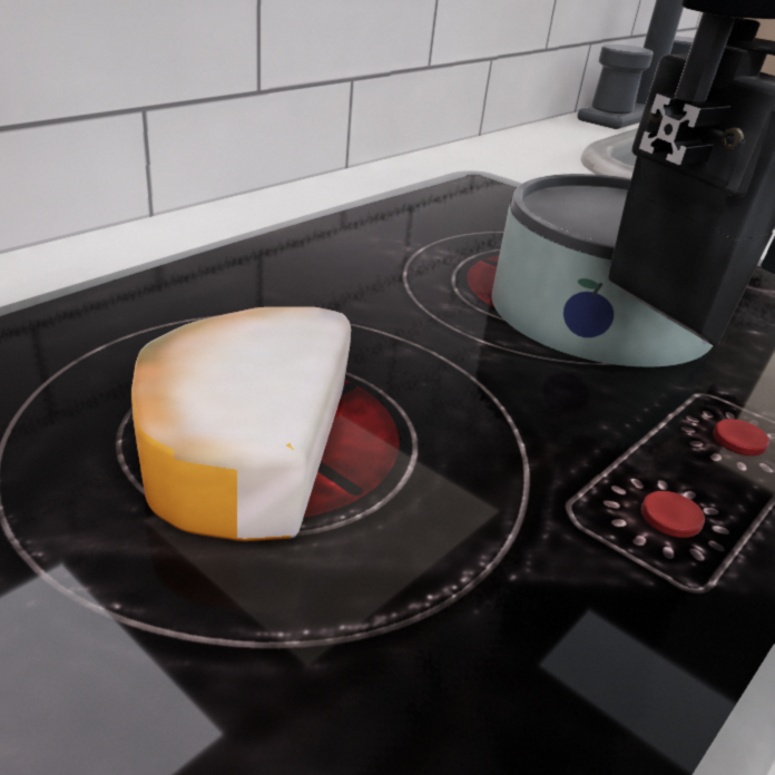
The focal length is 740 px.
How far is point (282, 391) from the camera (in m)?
0.136
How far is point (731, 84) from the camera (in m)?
0.129
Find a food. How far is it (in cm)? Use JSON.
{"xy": [256, 371], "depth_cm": 14.1}
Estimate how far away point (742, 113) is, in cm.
12.9
